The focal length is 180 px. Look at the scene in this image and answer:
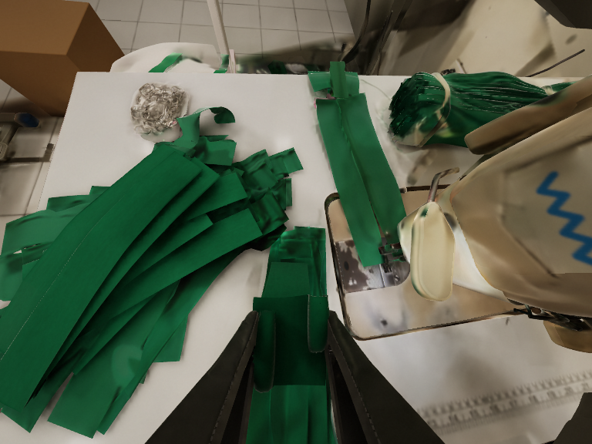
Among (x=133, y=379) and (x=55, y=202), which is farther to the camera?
(x=55, y=202)

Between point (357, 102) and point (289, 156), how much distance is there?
5.42 inches

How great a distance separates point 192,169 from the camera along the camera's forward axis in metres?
0.19

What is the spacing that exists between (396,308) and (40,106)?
1.90 m

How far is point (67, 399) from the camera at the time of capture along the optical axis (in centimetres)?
16.7

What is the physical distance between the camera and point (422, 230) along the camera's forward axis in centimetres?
11.2

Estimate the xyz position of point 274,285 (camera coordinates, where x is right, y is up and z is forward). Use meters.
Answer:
(-0.019, -0.057, 0.164)

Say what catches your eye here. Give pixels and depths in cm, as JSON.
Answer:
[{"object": "cream sewing machine", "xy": [511, 216], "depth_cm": 8.8}, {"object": "green fabric strip", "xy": [52, 334], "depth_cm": 15.2}, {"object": "long green strip", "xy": [358, 166], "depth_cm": 26.9}]

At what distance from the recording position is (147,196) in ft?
0.57

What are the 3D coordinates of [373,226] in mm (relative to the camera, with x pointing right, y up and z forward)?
(105, -6, 248)

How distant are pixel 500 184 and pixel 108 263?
28.1cm

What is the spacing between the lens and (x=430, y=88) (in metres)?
0.25

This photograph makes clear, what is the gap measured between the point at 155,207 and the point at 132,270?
6.6cm

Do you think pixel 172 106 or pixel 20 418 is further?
pixel 172 106

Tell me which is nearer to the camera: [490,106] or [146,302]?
[146,302]

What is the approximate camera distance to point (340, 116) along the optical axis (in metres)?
0.28

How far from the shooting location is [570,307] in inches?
2.98

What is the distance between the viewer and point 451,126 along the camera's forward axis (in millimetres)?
264
